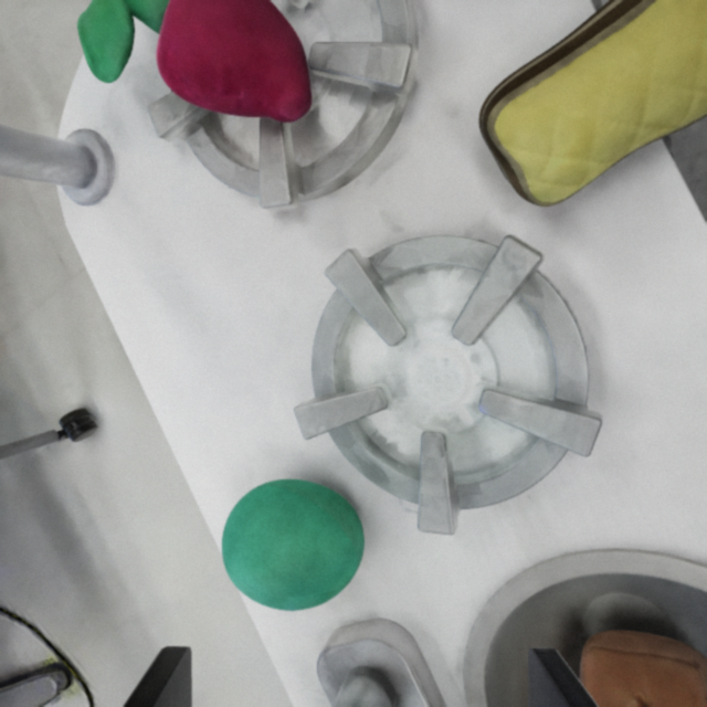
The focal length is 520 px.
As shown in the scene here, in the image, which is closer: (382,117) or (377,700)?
(382,117)

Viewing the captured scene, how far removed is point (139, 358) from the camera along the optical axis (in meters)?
0.324

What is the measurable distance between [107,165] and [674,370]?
31.5cm

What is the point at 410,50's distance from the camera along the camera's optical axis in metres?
0.213

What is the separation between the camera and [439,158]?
24.1 centimetres

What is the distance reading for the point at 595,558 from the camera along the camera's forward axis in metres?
0.237

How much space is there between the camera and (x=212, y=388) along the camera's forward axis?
307mm

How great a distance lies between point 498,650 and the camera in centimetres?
28.5

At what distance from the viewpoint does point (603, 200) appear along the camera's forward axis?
0.717 feet

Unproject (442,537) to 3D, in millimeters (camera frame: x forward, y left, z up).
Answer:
(267, -46, -94)

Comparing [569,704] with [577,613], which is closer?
[569,704]

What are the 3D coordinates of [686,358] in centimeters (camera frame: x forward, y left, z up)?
(21.6, -13.8, -0.2)

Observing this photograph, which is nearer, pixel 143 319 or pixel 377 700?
pixel 377 700

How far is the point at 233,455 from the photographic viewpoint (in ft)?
1.011

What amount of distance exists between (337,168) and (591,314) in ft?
0.437

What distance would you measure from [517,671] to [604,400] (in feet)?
0.573

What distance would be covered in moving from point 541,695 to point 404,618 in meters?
0.172
